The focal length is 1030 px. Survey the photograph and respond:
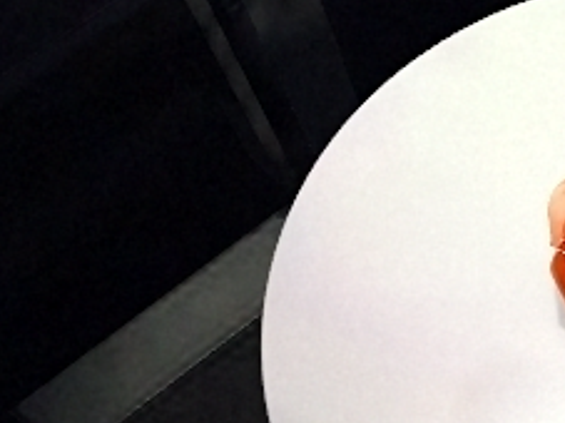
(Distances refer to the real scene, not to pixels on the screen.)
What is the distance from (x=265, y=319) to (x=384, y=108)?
1.029 ft

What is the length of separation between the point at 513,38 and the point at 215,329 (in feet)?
4.349

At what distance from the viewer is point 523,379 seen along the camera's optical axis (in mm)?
1012

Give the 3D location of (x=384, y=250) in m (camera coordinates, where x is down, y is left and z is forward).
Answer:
(0.043, -0.115, 1.149)

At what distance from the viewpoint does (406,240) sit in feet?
3.765

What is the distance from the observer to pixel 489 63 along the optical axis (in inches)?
49.69

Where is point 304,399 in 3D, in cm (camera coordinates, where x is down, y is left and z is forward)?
(19.5, -2.4, 107.2)

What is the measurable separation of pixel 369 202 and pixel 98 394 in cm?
140.2

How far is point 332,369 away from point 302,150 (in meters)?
1.154

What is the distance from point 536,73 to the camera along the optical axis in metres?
1.232

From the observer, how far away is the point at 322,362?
109.1 centimetres

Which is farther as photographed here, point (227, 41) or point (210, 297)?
point (210, 297)

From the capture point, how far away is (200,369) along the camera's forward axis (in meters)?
2.386

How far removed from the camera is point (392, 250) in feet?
3.759

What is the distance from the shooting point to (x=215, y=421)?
7.546ft

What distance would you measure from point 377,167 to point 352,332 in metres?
0.219

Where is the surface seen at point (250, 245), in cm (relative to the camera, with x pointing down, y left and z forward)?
(8.2, 7.6, 252.5)

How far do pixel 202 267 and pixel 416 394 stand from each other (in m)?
1.530

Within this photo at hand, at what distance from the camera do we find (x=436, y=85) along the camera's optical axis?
1.265 metres
